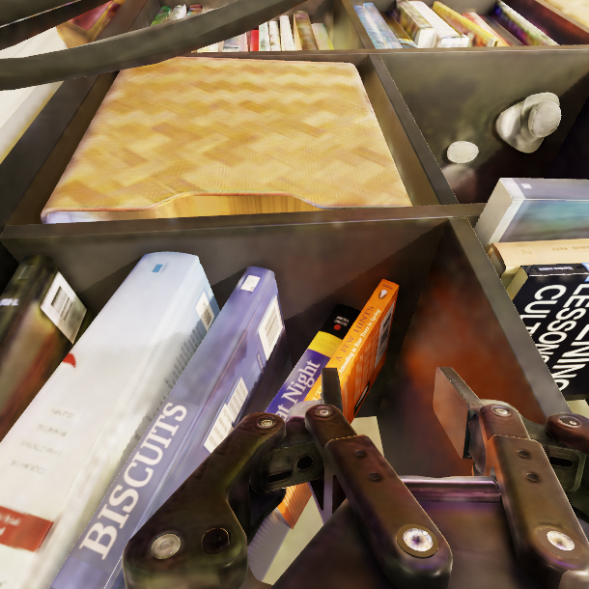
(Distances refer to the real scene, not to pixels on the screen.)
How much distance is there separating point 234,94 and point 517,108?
431 mm

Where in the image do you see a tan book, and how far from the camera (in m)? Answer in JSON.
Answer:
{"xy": [565, 253], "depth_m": 0.266}

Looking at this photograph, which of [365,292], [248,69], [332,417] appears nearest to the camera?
[332,417]

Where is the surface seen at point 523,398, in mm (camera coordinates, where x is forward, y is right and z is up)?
(200, 129, -58)

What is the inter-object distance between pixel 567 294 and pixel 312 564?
0.924 ft

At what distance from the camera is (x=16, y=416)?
0.249 metres

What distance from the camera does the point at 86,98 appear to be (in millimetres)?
437

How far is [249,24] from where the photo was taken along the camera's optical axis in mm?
74

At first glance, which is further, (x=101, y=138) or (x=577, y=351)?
(x=101, y=138)

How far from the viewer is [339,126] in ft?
1.322

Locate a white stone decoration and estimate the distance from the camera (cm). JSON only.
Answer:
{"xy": [506, 120], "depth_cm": 58.4}

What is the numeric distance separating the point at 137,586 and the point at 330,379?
94 millimetres

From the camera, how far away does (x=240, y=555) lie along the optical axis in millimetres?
69

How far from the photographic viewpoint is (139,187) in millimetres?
320

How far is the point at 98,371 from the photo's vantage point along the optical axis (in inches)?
8.92

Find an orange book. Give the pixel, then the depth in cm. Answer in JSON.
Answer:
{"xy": [364, 352], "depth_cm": 31.1}

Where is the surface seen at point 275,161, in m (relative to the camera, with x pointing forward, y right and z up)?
(0.352, -0.016, 0.120)

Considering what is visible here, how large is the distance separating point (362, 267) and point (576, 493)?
0.235 metres

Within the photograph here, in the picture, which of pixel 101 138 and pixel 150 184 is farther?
pixel 101 138

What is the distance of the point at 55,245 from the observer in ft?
0.954
